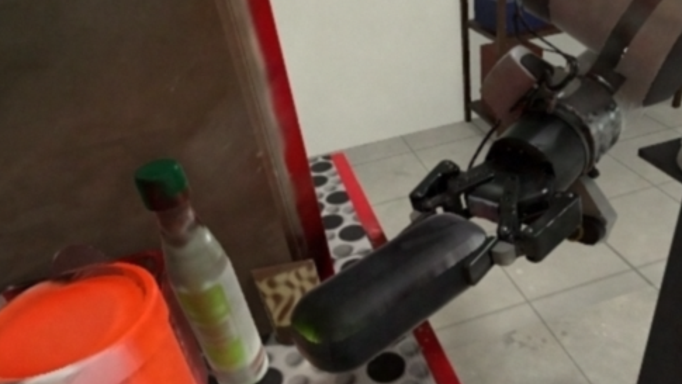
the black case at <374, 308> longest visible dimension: 6.4 in
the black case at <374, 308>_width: 2.5 in
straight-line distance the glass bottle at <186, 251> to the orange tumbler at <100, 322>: 4.4 in
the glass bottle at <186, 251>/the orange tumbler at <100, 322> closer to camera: the orange tumbler
